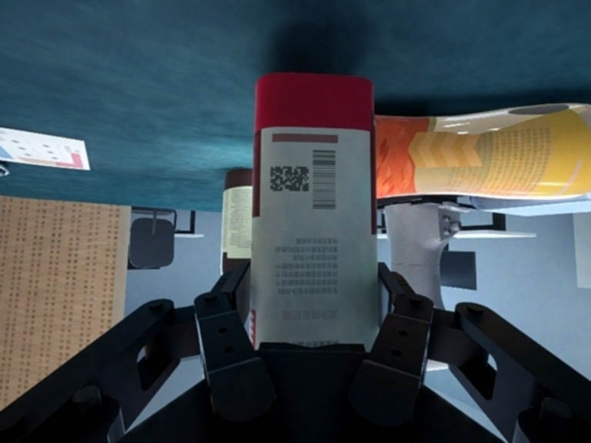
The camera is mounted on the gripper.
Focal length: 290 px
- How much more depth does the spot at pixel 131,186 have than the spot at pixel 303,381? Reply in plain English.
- By about 46.0 centimetres.
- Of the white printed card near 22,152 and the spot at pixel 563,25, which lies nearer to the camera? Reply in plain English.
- The spot at pixel 563,25, by the look of it.
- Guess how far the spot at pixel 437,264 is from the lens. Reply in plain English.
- 67.8 centimetres, roughly.
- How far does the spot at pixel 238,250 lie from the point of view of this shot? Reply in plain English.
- The depth is 37.5 centimetres.
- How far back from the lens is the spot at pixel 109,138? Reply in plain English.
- I'd say 28.9 centimetres.
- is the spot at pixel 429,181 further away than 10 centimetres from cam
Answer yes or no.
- Yes.
